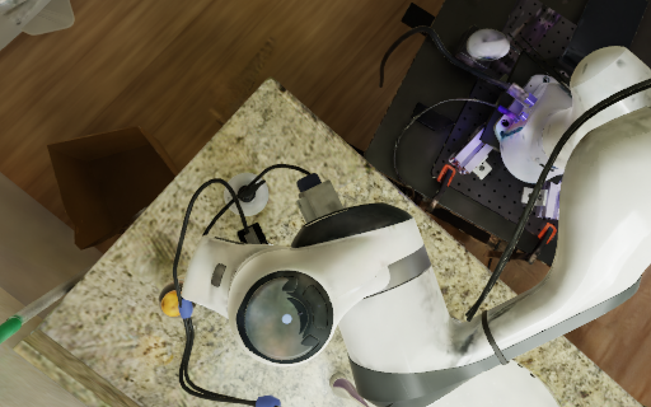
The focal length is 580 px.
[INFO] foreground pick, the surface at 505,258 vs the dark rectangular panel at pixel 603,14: surface at 505,258
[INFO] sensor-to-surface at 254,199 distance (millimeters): 891
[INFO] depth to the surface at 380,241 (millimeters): 475
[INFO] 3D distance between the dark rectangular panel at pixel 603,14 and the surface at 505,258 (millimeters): 976
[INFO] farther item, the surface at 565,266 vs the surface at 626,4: surface at 626,4
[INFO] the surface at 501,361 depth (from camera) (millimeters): 472
